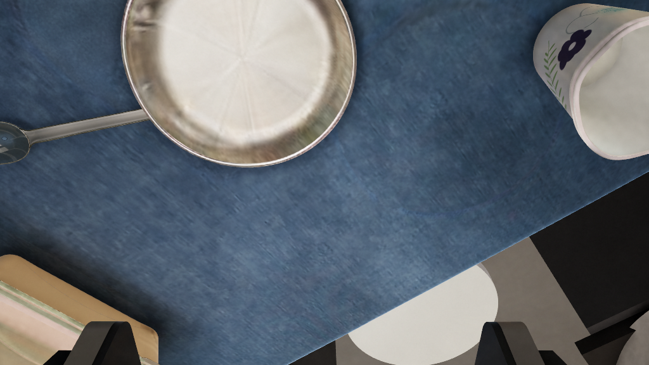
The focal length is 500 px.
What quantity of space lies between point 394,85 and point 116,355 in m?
0.258

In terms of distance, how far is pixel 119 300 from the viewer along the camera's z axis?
1.333 ft

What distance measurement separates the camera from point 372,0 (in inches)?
11.57

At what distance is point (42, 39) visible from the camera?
30.2 cm

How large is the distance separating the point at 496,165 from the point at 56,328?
12.71 inches

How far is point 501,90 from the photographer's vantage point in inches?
12.69

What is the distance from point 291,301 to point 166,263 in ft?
0.339

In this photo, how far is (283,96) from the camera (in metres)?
0.322

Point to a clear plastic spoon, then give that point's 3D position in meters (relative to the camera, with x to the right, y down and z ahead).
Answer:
(15, 148), at (-0.206, -0.023, 0.335)

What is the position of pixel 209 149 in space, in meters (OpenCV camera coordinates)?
(-0.076, -0.022, 0.330)

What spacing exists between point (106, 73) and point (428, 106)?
0.674 ft

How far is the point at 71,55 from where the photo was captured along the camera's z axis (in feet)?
1.009

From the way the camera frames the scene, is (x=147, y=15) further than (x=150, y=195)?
No

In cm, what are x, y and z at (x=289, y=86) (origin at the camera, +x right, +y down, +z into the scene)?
(-2.2, -6.1, 31.8)

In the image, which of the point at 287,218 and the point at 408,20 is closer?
the point at 408,20

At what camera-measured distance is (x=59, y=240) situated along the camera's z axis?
0.376 meters

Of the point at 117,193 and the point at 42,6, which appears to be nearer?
the point at 42,6

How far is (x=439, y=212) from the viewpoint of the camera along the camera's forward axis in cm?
36.8
